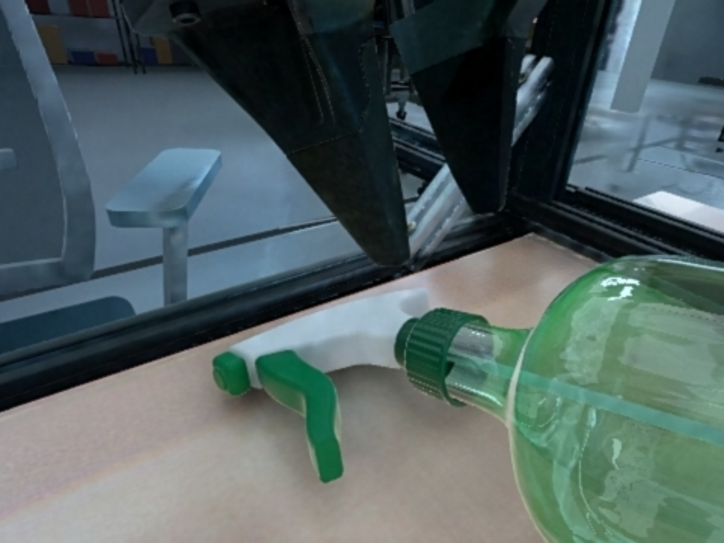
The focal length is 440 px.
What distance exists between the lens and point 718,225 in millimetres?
319

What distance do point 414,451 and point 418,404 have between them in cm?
2.0

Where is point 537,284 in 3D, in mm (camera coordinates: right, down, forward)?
(98, 7, 236)

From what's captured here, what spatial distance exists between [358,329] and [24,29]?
0.822m

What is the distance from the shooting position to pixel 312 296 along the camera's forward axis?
244 mm

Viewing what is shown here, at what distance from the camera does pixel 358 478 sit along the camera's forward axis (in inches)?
5.33

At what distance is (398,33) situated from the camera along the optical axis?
6.03 inches

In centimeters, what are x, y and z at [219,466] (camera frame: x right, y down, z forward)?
(-4.3, 6.0, 14.0)

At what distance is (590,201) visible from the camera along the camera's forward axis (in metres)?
0.310

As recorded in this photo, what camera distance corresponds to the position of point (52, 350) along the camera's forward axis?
187 millimetres

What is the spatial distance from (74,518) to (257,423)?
52 millimetres

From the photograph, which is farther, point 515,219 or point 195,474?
point 515,219

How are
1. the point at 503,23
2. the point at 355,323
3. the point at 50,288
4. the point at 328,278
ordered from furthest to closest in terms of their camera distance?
the point at 50,288, the point at 328,278, the point at 355,323, the point at 503,23

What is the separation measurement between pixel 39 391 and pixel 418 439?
14.8 centimetres

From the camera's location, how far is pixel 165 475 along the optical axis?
13.8 centimetres

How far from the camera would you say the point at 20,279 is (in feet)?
2.789

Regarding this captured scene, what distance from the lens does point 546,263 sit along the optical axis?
0.258 meters

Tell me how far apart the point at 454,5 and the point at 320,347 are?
121mm

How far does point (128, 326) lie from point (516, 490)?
0.168 meters

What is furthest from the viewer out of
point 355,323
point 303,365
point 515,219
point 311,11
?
point 515,219

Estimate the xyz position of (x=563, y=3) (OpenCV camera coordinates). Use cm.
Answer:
(11.8, -15.6, 24.6)

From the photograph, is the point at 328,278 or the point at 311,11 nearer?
the point at 311,11
